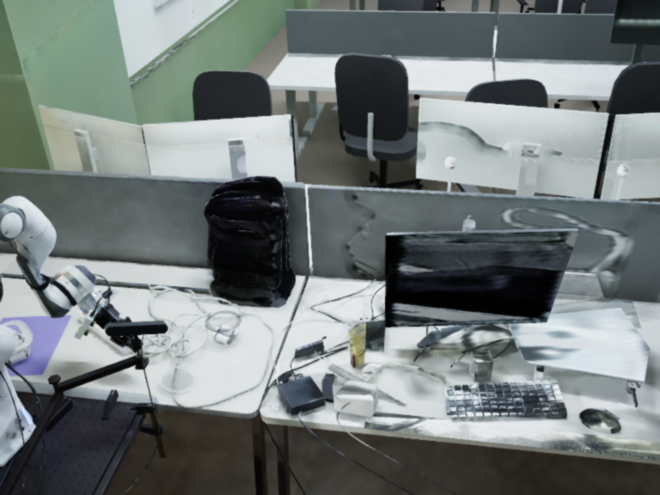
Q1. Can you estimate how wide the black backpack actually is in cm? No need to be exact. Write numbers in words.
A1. Thirty-one centimetres.

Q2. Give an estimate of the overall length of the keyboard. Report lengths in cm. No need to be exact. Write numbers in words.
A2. Thirty-six centimetres.

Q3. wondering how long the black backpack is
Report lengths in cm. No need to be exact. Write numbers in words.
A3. Forty-nine centimetres.

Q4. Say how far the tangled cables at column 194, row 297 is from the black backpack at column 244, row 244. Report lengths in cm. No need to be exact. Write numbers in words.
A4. Thirty centimetres.

